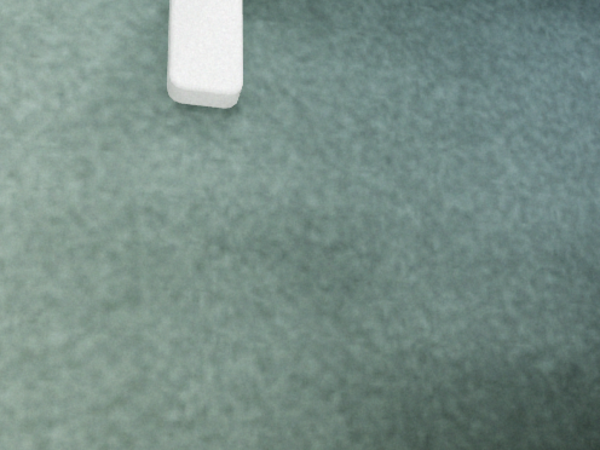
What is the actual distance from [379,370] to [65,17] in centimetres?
38.6

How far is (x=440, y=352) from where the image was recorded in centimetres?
56.7

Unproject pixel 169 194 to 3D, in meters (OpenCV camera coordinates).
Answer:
(-0.103, -0.023, 0.555)

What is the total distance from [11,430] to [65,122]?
0.238 meters

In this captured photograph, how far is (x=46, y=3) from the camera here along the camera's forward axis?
58.9 centimetres

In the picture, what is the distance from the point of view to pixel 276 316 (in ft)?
1.774

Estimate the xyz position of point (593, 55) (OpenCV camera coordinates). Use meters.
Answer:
(0.302, -0.173, 0.738)

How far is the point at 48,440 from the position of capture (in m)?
0.463

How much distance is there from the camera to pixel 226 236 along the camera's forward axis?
1.820 ft

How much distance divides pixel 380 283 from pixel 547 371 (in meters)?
0.164

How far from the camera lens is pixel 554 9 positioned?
2.452 ft

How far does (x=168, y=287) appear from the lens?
1.727ft

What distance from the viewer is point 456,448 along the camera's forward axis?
540 millimetres

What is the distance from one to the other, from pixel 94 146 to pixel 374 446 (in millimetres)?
319

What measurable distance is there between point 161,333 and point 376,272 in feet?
0.604

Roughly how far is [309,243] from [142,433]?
19.9 cm

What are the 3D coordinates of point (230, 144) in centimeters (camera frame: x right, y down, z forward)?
(-5.8, -6.6, 58.6)

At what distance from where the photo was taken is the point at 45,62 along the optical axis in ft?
1.867
